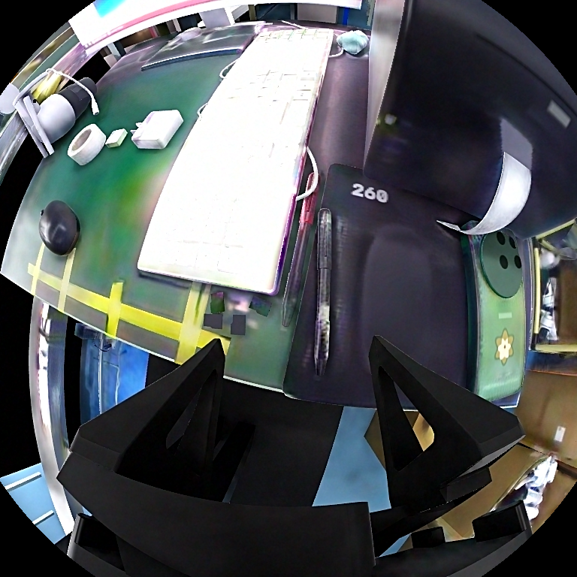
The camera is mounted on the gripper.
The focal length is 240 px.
Let me know the depth of the white keyboard at pixel x=243, y=194. Give it in cm. A rough figure will do. Reply in plain English.
Answer:
It's 17 cm away.
please estimate depth for the green slab at pixel x=484, y=288
Give it in cm. A rough figure will do. Reply in plain English.
Answer:
Maybe 15 cm.
depth from camera for the pen at pixel x=322, y=306
Give it in cm. A rough figure will do. Reply in plain English.
Answer:
Roughly 16 cm.
